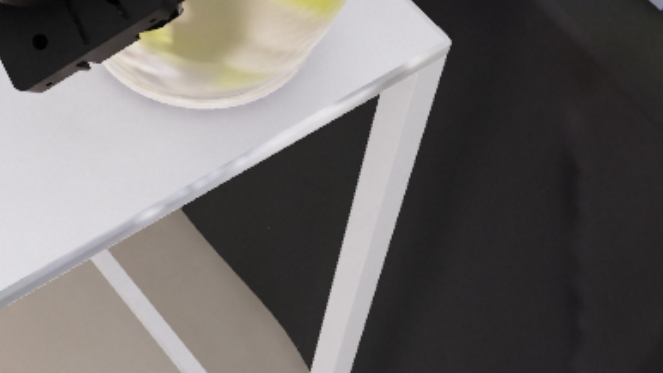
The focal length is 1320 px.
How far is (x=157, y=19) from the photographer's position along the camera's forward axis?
45.0 cm

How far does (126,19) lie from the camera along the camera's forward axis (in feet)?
1.458

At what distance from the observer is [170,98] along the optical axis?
750mm

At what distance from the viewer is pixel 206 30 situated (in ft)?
2.198

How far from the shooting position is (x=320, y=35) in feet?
2.400

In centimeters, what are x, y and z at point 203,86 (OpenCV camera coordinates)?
(-7.1, -5.5, 72.8)

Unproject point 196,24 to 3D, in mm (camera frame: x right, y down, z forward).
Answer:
(-68, -82, 666)

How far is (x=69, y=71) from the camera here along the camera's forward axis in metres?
0.456

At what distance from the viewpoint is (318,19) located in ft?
2.307

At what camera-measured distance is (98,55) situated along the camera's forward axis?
0.456m

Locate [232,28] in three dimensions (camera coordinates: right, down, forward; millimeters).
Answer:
(-50, -81, 671)

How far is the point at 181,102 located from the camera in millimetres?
750
